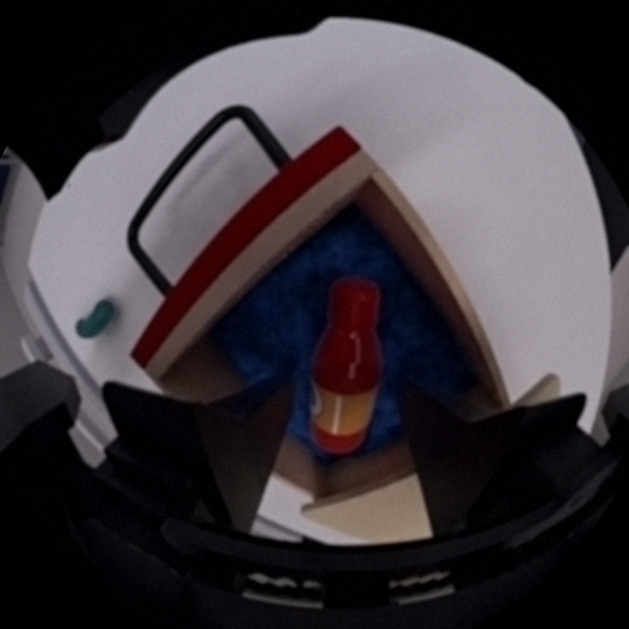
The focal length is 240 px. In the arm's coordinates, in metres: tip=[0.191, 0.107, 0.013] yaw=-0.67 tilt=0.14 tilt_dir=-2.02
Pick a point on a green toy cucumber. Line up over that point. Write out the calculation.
Green toy cucumber: at (94, 324)
Where the gripper would land: (345, 371)
Offset right in the picture ≈ -0.219 m
Offset up in the picture ≈ 0.000 m
Picture right, in the arm's axes = (cos(yaw), sin(yaw)) = (cos(-0.67), sin(-0.67)) = (0.784, -0.621)
Picture up, in the arm's axes = (-sin(yaw), cos(yaw)) = (0.621, 0.784)
Move = offset right · picture right + offset up · picture up = -0.219 · (0.784, -0.621) + 0.000 · (0.621, 0.784) = (-0.172, 0.136) m
Target = tip + move = (0.191, 0.107) + (-0.172, 0.136) = (0.019, 0.243) m
Length of the move = √((-0.172)² + 0.136²) = 0.219 m
Lined up already (within 0.02 m)? 0.219 ≥ 0.02, so no
